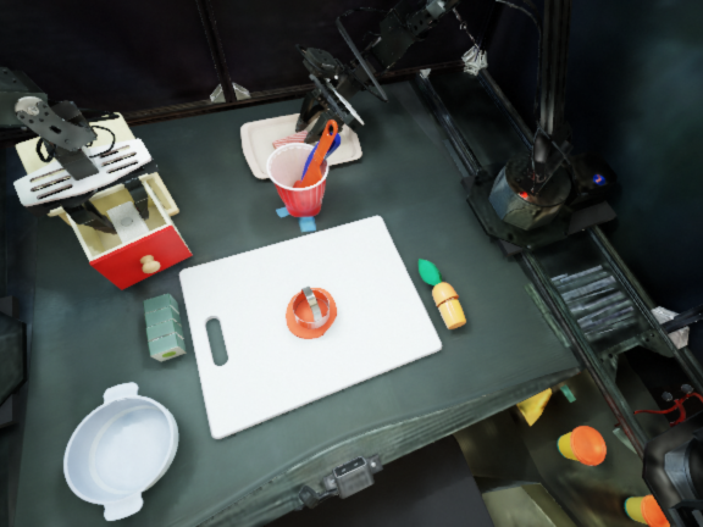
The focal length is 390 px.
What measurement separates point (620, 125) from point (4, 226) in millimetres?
1112

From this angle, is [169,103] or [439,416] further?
[169,103]

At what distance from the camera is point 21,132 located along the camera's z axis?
77.9 cm

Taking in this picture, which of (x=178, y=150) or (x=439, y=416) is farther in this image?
(x=178, y=150)

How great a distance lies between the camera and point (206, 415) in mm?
579

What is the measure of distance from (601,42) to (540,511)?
2.872 feet

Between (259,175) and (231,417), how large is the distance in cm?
43.2

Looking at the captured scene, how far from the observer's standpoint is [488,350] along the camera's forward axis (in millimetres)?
632

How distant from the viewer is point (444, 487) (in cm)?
66.0

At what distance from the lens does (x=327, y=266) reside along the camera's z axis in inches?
26.96

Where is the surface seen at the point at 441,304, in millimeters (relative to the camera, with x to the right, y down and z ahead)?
(156, 69, 644)

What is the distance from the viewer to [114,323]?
0.64m

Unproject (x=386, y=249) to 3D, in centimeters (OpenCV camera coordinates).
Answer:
(6.8, -2.6, 70.4)

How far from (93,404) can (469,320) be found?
1.891 feet

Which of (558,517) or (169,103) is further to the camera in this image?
(169,103)

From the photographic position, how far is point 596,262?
28.27 inches

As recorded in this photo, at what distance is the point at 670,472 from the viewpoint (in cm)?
51.9
